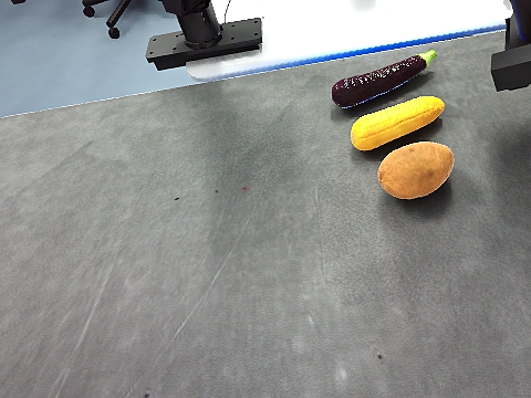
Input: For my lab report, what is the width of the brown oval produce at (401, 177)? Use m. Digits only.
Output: 0.061
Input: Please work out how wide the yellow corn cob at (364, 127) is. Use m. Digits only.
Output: 0.039
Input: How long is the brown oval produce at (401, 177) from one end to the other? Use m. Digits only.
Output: 0.086
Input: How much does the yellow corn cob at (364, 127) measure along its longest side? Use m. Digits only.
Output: 0.131
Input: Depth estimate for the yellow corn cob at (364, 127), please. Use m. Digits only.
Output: 0.552
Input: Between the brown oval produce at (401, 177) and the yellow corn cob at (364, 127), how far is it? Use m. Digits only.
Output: 0.098
